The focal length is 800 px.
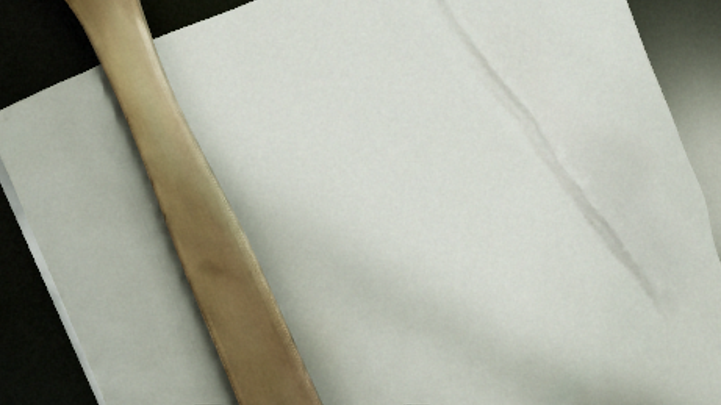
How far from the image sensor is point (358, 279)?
0.209 meters

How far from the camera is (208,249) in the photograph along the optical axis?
20.0 cm

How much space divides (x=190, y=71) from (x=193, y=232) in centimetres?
4.2

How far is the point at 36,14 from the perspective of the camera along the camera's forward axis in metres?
0.208

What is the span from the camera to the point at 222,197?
7.90 inches

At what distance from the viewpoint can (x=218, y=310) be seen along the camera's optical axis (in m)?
0.200

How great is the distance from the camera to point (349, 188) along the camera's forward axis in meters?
0.208

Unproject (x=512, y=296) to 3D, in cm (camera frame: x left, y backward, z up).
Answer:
(-4.0, -21.0, -2.5)

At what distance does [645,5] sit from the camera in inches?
8.31

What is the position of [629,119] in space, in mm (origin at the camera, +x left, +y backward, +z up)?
(-70, -210, 22)

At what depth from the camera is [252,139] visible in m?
0.208

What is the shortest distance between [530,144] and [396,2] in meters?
0.051

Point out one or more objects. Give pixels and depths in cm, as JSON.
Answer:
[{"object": "wooden spoon", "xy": [108, 17], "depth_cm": 19.8}]

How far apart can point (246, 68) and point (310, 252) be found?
2.00 inches

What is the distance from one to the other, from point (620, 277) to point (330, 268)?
76mm
